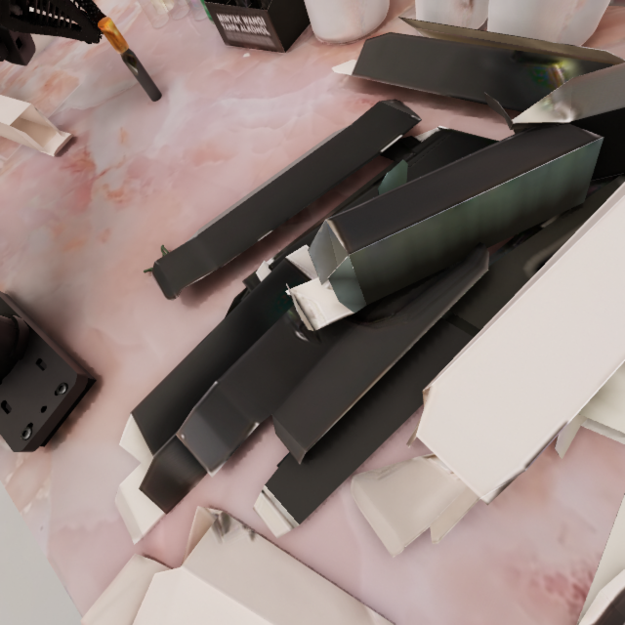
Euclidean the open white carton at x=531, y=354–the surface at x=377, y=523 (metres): 0.118
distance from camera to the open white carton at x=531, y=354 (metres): 0.145
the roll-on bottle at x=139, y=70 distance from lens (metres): 0.408
